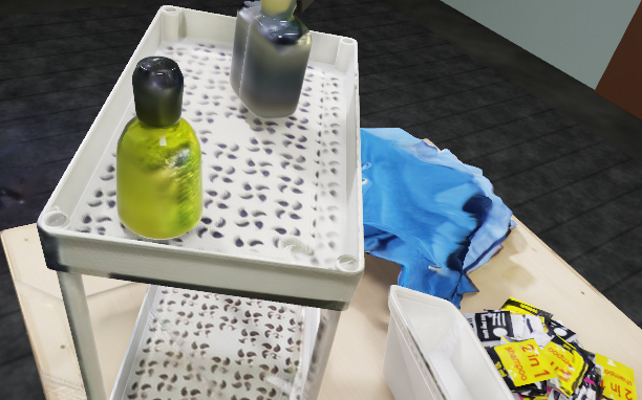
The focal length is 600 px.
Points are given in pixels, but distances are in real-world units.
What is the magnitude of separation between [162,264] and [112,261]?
0.026 metres

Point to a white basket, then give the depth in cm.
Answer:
(464,378), 58.6 cm

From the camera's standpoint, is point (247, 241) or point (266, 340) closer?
point (247, 241)

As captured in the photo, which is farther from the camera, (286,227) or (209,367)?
(209,367)

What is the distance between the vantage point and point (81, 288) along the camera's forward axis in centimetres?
33.8

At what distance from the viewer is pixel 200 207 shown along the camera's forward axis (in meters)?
0.346

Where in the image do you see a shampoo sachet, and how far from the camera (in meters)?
(618, 385), 0.621 meters

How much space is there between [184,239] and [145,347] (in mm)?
259

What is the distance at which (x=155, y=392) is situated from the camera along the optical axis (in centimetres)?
52.8

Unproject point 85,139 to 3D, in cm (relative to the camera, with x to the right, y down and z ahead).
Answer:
(-14.0, -3.6, 35.7)

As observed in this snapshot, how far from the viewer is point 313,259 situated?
1.161ft

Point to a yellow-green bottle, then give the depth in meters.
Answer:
(172, 176), 0.313 meters

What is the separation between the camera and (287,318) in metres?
0.621

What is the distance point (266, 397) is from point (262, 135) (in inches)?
9.82

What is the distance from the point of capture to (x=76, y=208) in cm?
34.9

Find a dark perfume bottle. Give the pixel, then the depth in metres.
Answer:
(285,57), 0.405 metres

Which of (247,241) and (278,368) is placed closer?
(247,241)

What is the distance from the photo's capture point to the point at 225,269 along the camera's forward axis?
12.30 inches

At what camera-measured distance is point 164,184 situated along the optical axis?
0.314 m

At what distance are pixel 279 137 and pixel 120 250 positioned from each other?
17.1cm

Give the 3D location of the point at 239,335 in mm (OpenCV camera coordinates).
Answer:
(-81, 134, 593)
